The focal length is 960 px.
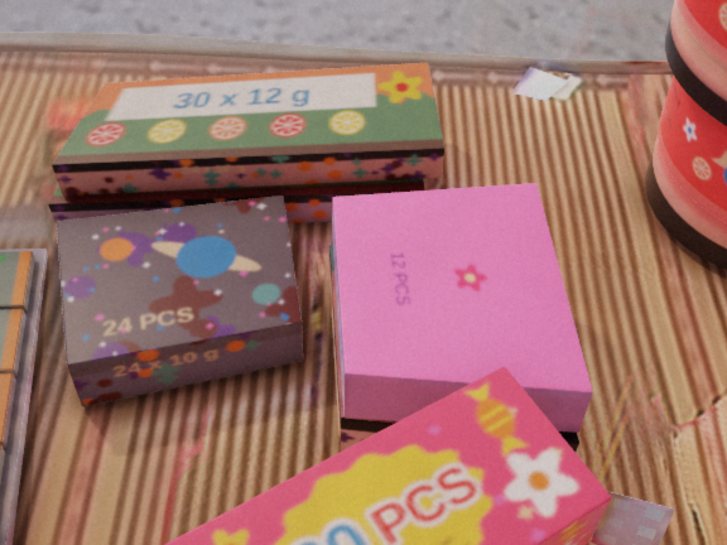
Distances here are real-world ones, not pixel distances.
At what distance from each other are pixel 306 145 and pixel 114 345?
0.19 metres

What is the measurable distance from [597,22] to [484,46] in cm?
20.4

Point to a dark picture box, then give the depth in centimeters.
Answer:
(148, 281), 61.0 centimeters

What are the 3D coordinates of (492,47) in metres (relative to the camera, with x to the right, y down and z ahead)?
(0.206, -0.359, 1.518)

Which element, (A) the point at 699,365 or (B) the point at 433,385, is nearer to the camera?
(B) the point at 433,385

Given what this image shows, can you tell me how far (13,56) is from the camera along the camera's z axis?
0.82m

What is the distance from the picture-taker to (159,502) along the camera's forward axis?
0.57 metres

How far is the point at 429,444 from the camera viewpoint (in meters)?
0.41

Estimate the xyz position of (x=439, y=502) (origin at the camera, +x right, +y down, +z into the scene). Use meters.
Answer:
(0.032, 0.097, 0.400)

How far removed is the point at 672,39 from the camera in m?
0.61

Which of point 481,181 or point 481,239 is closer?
point 481,239

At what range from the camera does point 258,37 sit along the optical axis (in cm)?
153.7

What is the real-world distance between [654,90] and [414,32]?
2.543 ft

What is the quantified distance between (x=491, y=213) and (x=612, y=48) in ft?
3.41

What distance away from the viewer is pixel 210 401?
0.61 meters

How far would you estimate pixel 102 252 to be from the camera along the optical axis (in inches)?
24.68

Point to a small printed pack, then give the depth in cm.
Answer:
(4, 284), 64.6 cm

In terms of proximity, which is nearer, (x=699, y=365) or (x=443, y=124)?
(x=699, y=365)

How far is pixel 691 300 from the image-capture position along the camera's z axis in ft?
2.16
